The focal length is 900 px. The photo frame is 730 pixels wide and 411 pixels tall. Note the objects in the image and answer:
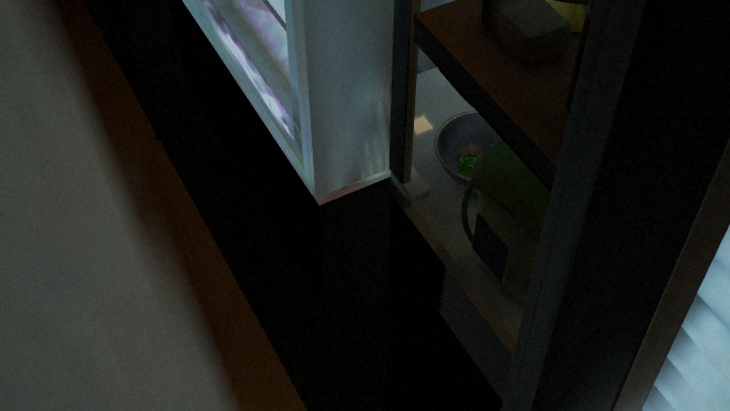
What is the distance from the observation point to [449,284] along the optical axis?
1.504 m

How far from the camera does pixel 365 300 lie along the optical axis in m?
1.812

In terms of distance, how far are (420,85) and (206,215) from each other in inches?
46.47

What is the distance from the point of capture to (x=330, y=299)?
174.4cm

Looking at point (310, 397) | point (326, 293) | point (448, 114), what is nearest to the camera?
point (326, 293)

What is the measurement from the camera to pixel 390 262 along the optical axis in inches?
72.50

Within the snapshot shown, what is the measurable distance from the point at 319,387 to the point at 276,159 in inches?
25.39

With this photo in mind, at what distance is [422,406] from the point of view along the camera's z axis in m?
2.013

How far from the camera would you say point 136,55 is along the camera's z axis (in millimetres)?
2820

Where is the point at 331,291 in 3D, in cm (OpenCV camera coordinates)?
(-6.5, 16.5, 172.5)

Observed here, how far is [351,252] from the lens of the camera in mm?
1668

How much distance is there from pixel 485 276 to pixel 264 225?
136.8 centimetres

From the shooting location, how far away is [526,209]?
4.599 ft

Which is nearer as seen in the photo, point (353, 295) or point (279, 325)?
point (353, 295)

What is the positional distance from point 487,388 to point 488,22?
70.2cm

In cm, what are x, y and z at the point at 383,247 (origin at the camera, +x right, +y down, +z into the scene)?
(3.6, 8.0, 170.9)

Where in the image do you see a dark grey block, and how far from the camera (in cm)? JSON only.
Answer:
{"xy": [516, 15], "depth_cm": 115.7}

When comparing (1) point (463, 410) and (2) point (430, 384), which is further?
(2) point (430, 384)
